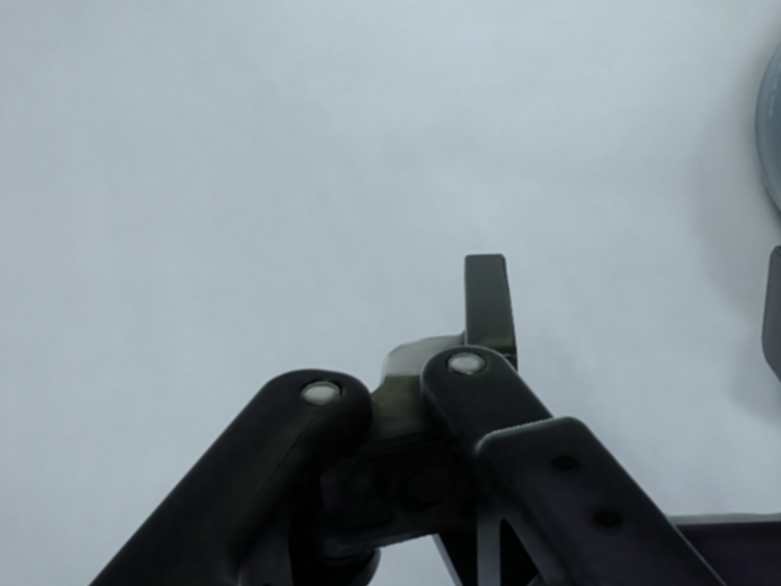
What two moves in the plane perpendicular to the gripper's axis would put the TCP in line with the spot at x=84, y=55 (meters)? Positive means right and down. [-0.146, -0.019]
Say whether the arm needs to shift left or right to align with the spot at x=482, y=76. left
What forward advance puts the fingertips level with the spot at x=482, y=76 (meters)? 0.137
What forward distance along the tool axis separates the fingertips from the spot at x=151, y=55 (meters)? 0.139
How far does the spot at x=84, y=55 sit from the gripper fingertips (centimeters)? 20.3
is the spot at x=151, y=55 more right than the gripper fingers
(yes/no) no
